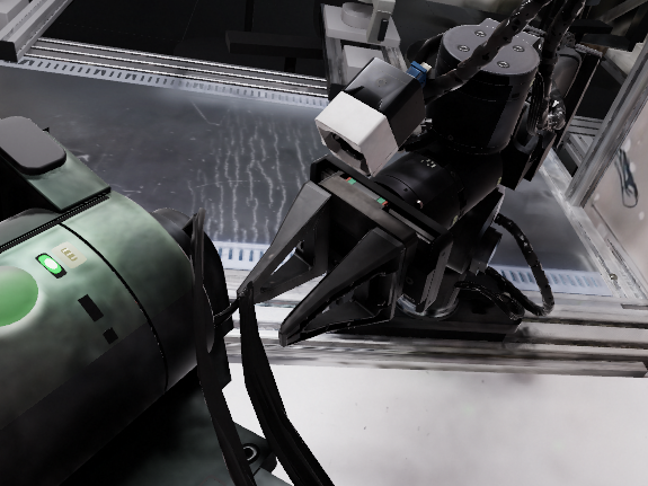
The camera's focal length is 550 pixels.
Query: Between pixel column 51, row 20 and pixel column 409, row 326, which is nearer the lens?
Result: Pixel column 409, row 326.
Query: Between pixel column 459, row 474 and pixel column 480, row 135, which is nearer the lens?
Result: Pixel column 480, row 135.
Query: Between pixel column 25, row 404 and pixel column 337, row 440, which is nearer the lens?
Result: Pixel column 25, row 404.
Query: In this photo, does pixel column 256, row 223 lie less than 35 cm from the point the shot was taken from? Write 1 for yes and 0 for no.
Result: 0
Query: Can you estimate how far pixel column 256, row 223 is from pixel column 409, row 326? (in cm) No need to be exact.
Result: 22 cm.
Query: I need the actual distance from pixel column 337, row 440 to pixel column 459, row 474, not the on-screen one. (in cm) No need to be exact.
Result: 10 cm.
